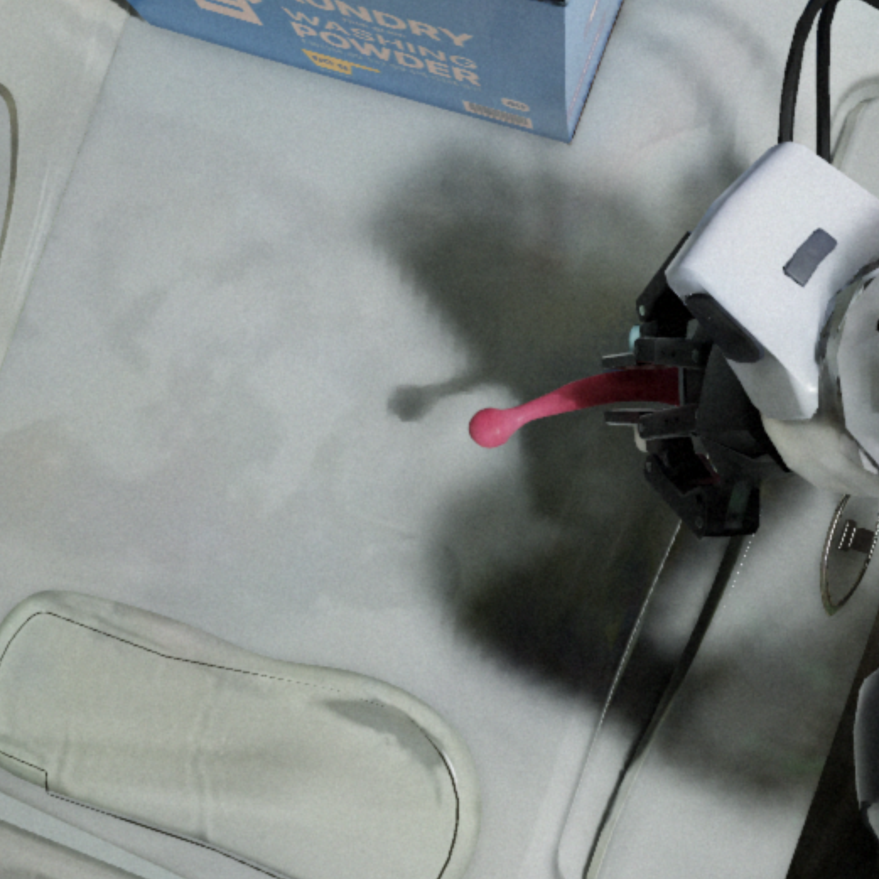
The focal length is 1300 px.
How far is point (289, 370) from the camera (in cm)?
79.6
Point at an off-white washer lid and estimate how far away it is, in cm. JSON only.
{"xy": [365, 841], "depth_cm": 76.8}
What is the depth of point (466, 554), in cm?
77.5
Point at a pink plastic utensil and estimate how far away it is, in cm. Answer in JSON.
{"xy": [640, 387], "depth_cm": 64.1}
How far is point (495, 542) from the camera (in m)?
0.77
